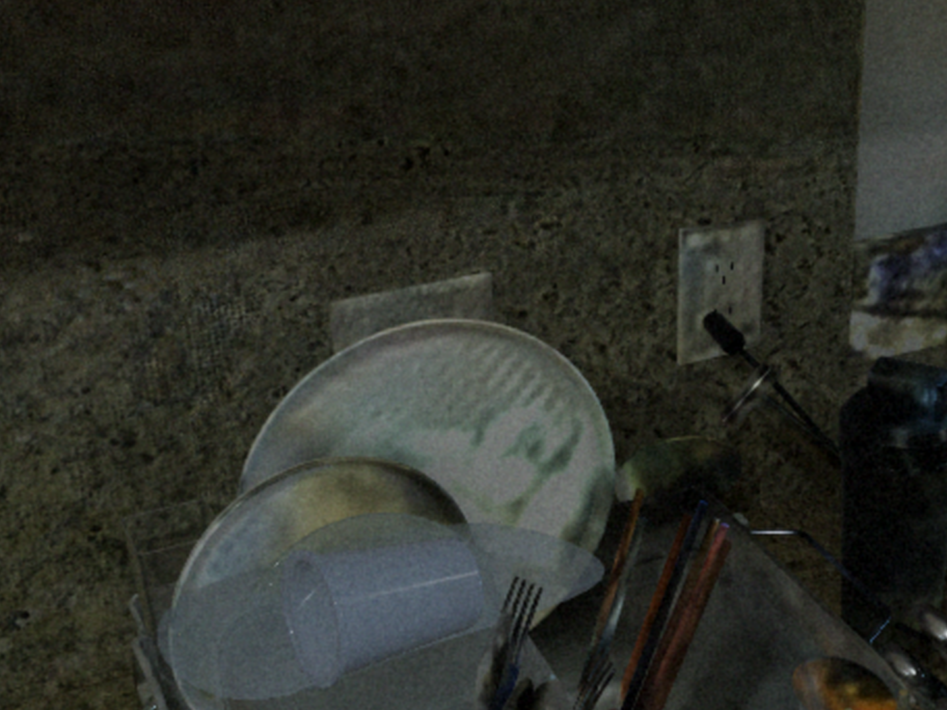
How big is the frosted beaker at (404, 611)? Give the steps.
Physical size ≈ 11.3 cm
Edges: (284, 622), (483, 604)
Apparent size = √((483 - 284)² + (622 - 604)²) = 200 px
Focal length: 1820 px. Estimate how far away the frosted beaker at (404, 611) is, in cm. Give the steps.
Depth = focal length · physical size / apparent size = 1820 · 11.3 / 200 = 102.8 cm
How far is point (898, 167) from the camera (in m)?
1.467
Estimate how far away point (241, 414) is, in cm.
126.5
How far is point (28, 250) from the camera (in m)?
1.148
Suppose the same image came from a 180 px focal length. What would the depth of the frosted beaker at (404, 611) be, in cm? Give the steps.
Depth = focal length · physical size / apparent size = 180 · 11.3 / 200 = 10.2 cm
